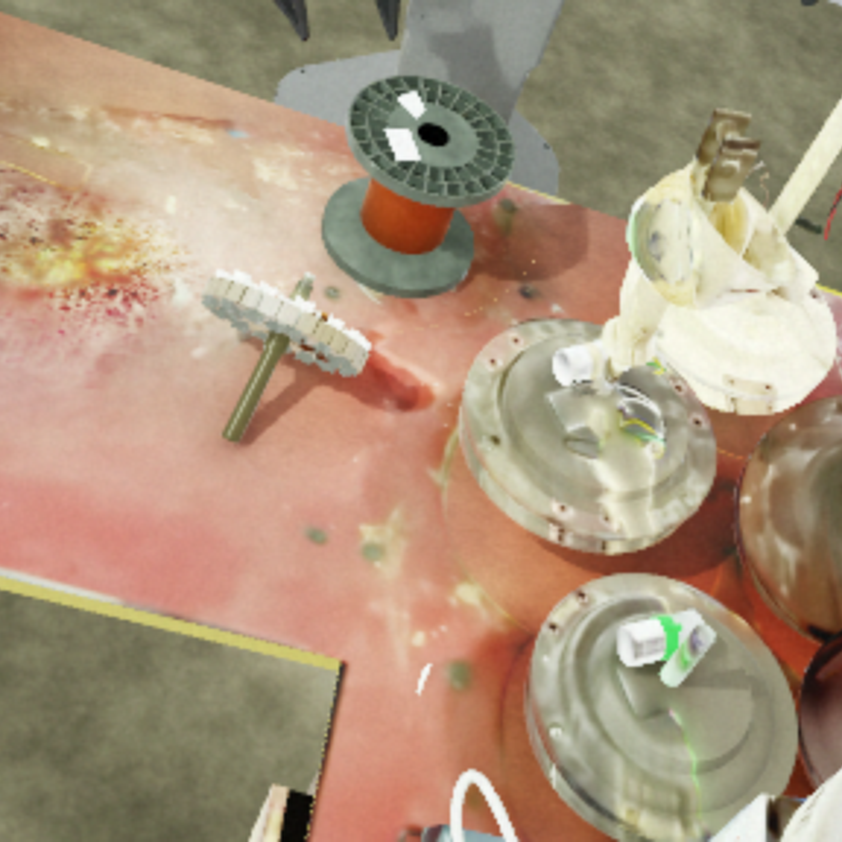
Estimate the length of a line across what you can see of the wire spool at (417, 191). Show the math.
True size ≈ 19.7 cm
Edge pixels: (392, 295), (445, 82)
Size in the image = √((445 - 392)² + (295 - 82)²) = 219 px
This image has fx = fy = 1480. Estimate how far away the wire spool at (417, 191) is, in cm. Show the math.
Distance = focal length × true size / size in the image = 1480 × 19.7 / 219 = 133.1 cm
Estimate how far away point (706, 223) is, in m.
1.005
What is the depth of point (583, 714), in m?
1.064
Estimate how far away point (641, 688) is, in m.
1.076
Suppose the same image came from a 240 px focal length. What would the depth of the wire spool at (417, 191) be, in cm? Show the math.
Distance = focal length × true size / size in the image = 240 × 19.7 / 219 = 21.6 cm
